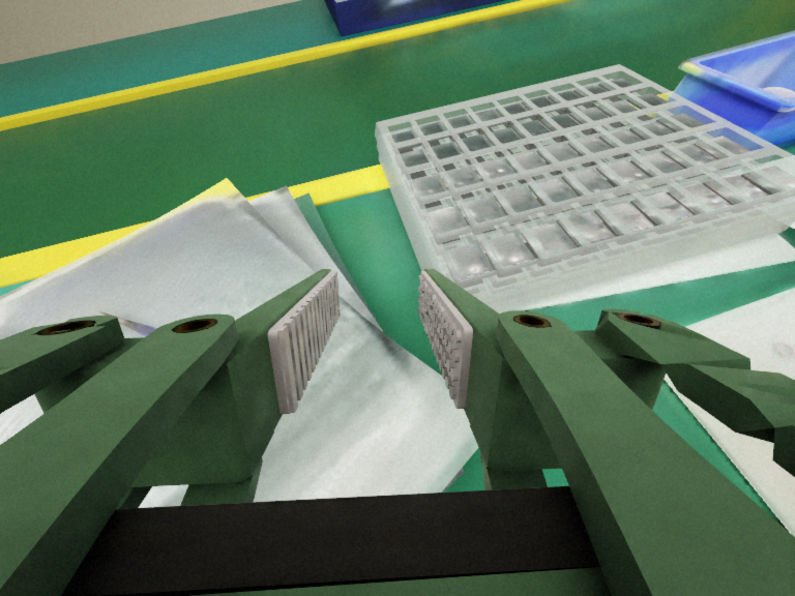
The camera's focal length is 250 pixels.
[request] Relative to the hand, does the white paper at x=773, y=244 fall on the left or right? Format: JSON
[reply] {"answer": "right"}
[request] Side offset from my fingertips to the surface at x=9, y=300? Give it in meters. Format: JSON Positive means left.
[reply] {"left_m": 0.26}
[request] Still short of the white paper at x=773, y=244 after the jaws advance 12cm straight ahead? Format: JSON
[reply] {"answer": false}
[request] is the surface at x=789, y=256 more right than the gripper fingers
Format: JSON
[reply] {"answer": true}
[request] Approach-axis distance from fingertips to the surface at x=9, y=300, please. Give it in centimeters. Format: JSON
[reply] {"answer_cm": 6}
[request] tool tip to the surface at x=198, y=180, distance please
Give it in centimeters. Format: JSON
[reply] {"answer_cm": 34}
